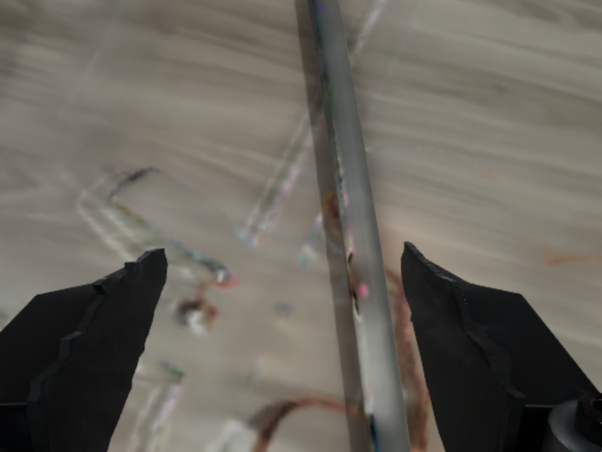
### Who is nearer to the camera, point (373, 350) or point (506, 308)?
Point (506, 308).

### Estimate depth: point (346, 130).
0.353 m.

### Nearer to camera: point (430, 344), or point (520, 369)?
Point (520, 369).

